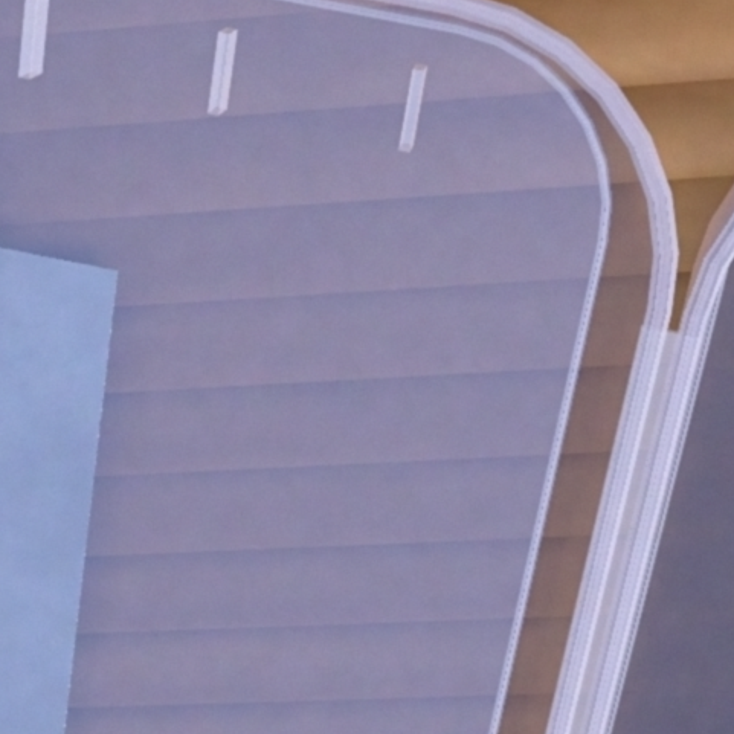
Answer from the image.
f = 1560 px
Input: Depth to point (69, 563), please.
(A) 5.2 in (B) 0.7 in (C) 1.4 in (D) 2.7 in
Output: A
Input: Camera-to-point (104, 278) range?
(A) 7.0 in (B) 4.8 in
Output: B
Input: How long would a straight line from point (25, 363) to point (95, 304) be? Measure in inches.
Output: 0.3 in
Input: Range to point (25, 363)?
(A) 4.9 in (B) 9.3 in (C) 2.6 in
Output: A
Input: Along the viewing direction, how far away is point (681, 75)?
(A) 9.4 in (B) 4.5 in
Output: B
